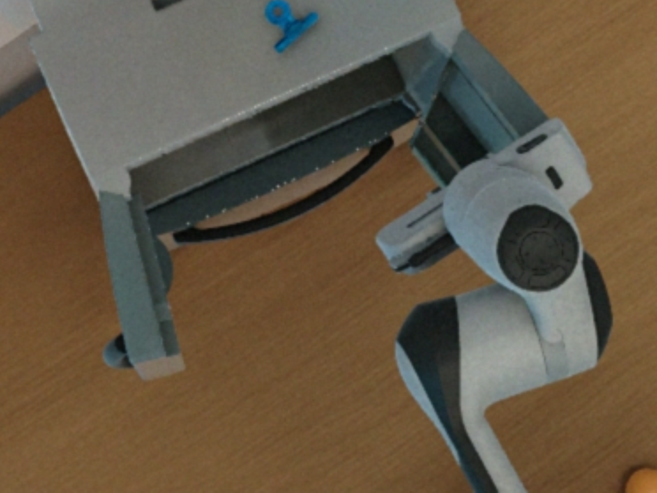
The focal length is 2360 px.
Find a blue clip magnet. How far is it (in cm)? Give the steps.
Location: (292, 25)
Endpoints: (268, 1), (299, 35)
Apparent size = sqrt((299 - 268)**2 + (35 - 1)**2) = 46 px
Actual size ~ 4.4 cm
Depth = focal length * actual size / apparent size = 2360 * 4.4 / 46 = 225.7 cm
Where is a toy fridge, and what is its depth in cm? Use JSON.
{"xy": [172, 156], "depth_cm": 255.6}
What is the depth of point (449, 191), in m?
2.076
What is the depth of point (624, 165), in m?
2.801
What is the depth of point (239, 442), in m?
2.733
